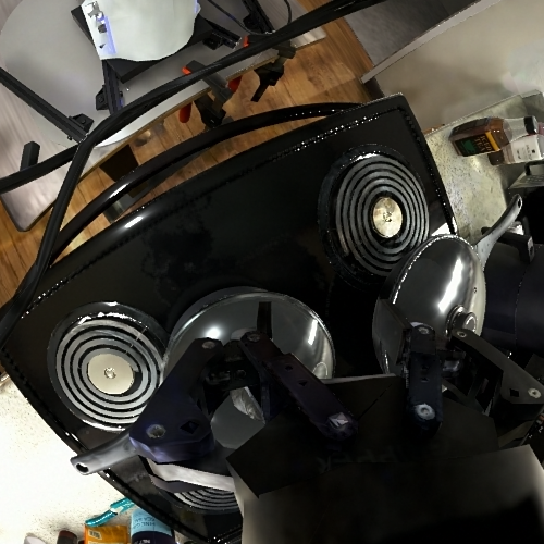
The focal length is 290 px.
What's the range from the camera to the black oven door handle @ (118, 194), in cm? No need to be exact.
35 cm.

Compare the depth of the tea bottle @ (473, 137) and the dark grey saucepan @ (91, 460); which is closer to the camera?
The dark grey saucepan.

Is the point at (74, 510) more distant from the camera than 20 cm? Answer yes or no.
Yes.

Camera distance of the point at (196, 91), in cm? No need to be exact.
39 cm.

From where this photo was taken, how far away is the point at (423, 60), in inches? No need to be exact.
39 in.

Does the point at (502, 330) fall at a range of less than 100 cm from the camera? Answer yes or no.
Yes.

